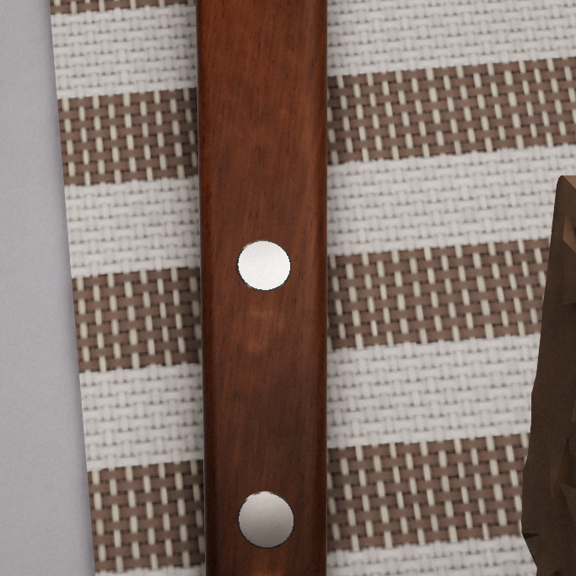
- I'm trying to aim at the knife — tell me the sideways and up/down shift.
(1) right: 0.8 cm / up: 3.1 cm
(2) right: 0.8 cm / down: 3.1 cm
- (2) right: 0.8 cm / down: 3.1 cm
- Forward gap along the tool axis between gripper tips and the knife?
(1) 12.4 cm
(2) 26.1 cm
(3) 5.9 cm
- (3) 5.9 cm
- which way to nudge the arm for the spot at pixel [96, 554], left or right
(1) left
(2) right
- (1) left
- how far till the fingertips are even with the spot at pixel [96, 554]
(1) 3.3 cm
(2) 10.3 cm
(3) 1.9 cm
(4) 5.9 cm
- (4) 5.9 cm
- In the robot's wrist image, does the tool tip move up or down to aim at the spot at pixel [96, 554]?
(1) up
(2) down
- (2) down
